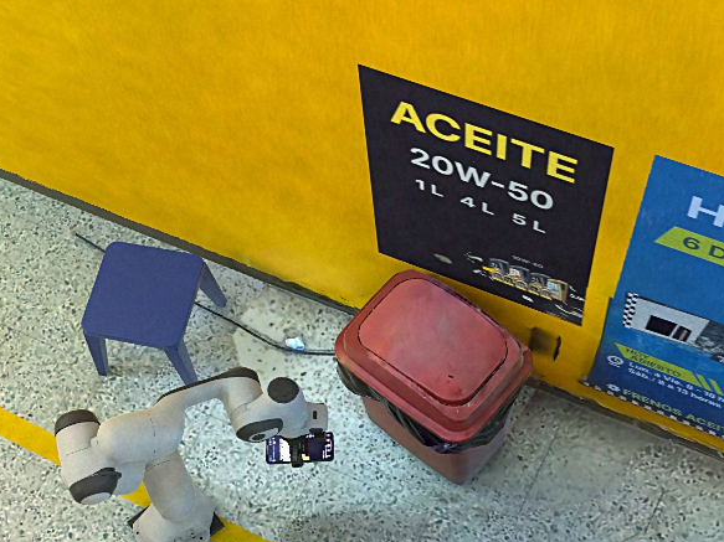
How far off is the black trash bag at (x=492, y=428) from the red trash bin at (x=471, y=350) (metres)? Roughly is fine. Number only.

0.2

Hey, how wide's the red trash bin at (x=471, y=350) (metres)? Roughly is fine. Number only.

0.4

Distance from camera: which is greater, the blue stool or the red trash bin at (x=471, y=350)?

blue stool

